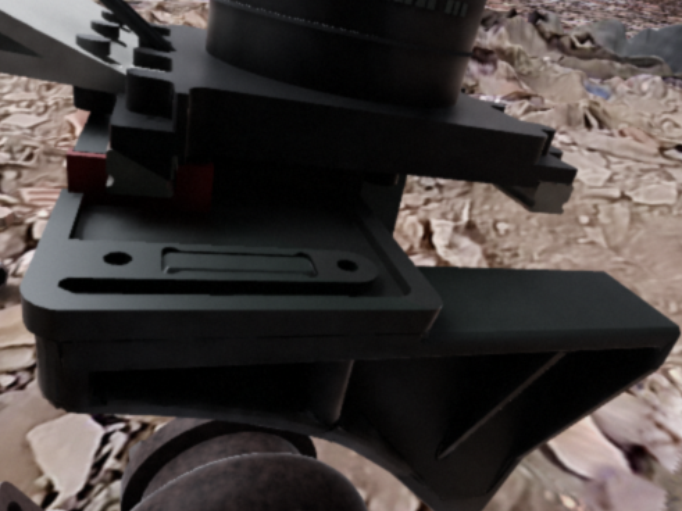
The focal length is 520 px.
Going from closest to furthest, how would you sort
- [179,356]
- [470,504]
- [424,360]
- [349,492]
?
[179,356]
[424,360]
[470,504]
[349,492]

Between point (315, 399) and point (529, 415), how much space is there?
0.064 meters

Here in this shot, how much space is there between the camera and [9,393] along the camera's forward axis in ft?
0.891

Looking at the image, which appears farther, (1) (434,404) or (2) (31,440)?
(2) (31,440)

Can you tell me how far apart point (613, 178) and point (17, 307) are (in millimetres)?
551

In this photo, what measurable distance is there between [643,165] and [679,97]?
0.437m

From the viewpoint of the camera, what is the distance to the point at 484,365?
0.336 feet

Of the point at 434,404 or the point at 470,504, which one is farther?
the point at 470,504

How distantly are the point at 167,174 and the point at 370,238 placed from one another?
0.108 ft

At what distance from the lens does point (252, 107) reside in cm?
8.0

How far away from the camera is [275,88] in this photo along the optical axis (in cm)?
8.7

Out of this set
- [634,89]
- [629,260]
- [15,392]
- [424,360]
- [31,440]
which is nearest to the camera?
[424,360]

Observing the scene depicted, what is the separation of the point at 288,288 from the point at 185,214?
0.026 m

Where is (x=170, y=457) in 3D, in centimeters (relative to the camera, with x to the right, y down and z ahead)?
(-5.7, 6.8, 17.4)

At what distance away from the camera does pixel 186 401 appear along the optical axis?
2.62 inches

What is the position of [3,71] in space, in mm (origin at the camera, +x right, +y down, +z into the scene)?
(-52, -29, 81)

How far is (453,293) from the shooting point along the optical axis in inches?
3.32

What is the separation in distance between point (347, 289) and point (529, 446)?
0.077 meters

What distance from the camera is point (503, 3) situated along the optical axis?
1707mm

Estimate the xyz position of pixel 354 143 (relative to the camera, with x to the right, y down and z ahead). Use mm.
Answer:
(3, -19, 88)

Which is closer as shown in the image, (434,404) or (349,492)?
(434,404)

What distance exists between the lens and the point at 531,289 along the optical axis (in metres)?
0.091

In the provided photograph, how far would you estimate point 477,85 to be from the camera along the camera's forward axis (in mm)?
814
